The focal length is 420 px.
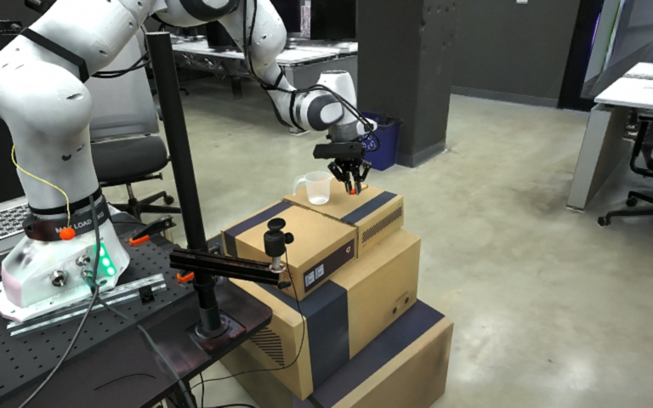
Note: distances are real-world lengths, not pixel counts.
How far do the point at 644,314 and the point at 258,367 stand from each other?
5.607 ft

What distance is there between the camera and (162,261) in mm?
904

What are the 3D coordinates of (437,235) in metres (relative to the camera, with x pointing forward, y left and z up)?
(2.521, -0.658, -0.189)

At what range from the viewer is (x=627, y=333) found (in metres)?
1.791

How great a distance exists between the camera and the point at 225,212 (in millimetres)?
2839

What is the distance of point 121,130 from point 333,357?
2.055 meters

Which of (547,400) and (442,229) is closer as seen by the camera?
(547,400)

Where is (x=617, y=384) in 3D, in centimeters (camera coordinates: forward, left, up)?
(156.6, -107.4, -66.6)

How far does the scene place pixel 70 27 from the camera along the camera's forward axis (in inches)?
25.47

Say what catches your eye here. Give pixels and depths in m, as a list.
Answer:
- clear plastic cup [320, 184]: 1.306 m

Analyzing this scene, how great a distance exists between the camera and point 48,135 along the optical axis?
0.605 m

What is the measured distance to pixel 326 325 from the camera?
112.5 cm

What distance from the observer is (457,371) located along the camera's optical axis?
1.637m

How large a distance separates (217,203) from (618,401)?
2.421 meters

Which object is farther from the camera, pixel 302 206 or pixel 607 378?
pixel 607 378

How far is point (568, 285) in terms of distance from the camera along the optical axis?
6.840 ft

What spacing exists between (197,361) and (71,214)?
0.326 m

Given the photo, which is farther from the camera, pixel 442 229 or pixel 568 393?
pixel 442 229
